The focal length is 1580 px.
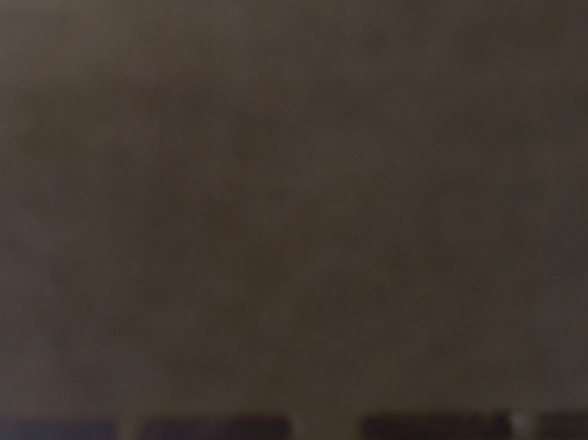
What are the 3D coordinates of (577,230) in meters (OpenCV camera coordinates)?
(0.019, 0.001, 0.107)

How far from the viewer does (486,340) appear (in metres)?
0.11

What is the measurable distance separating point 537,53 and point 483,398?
0.03 metres

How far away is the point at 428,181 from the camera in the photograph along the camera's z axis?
4.16 inches

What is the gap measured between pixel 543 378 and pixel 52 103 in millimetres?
39

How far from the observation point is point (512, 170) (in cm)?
10.6

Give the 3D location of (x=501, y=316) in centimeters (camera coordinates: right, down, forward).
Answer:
(1.4, 0.7, 10.9)

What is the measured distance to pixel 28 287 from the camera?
107 mm

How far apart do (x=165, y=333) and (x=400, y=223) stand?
0.70 inches

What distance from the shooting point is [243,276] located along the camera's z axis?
0.352ft

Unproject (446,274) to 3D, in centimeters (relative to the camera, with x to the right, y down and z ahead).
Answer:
(1.0, 0.4, 10.8)

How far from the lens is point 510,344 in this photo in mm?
110

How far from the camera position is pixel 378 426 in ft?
0.37

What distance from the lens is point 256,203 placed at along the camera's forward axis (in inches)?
4.16

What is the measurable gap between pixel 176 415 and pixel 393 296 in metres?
0.02

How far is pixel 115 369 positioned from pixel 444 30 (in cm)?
3.2

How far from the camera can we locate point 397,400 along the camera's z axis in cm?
11.1

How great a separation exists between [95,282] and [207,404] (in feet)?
0.04
